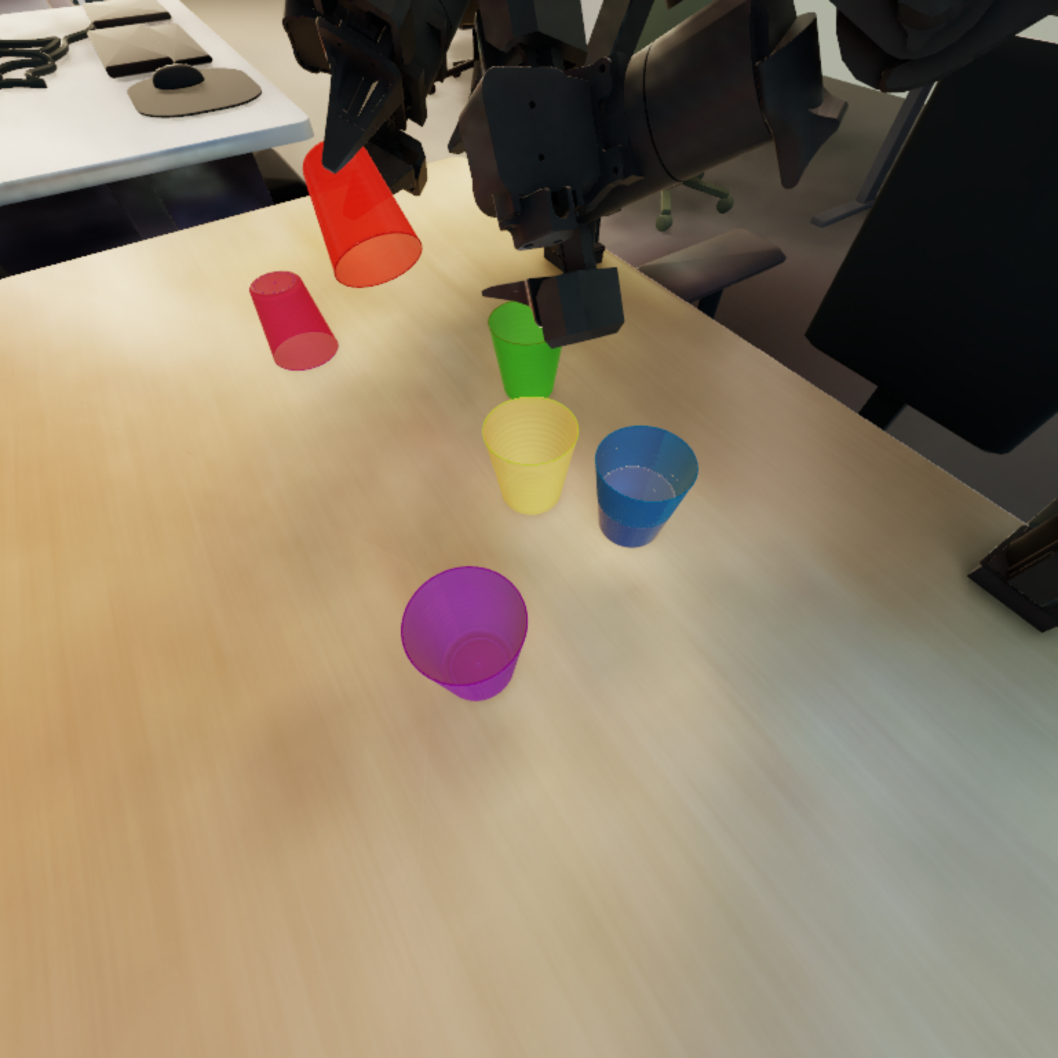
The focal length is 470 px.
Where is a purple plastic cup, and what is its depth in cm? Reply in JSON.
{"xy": [470, 630], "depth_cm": 36.4}
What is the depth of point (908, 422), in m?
1.504
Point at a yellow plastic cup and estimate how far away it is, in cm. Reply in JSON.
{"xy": [526, 466], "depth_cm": 35.4}
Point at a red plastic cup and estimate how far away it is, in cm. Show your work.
Pixel: (376, 223)
Edge pixels: (318, 223), (395, 199)
Size in the image = sqrt((395 - 318)**2 + (223 - 199)**2) = 81 px
Actual size ~ 6.2 cm
Depth = focal length * actual size / size in the image = 470 * 6.2 / 81 = 36.0 cm
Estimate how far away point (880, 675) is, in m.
0.344
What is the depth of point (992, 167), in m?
0.655
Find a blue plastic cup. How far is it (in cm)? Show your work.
Pixel: (639, 473)
Edge pixels: (646, 426), (646, 544)
Size in the image = 544 - 426 = 118 px
Actual size ~ 9.7 cm
Depth = focal length * actual size / size in the image = 470 * 9.7 / 118 = 38.6 cm
